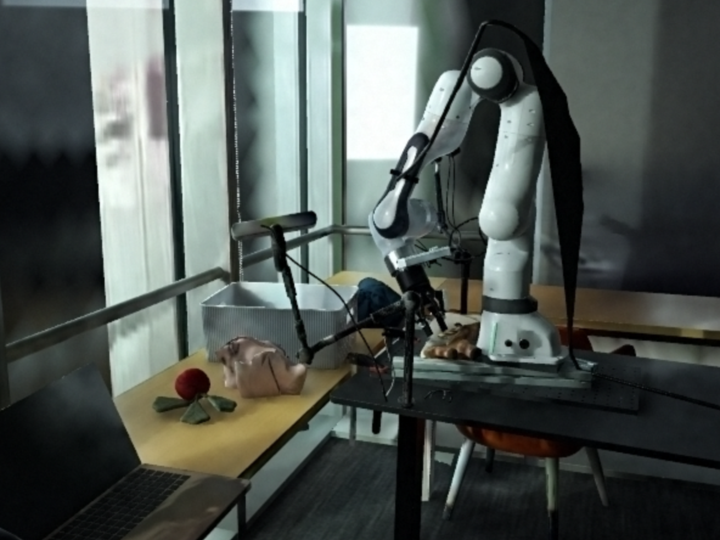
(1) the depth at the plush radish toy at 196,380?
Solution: 1.69 metres
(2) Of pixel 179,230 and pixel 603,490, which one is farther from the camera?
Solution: Pixel 603,490
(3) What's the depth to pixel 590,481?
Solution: 2.99 metres
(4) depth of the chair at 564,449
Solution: 2.44 metres
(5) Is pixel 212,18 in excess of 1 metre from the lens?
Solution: Yep
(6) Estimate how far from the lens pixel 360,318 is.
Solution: 2.35 metres
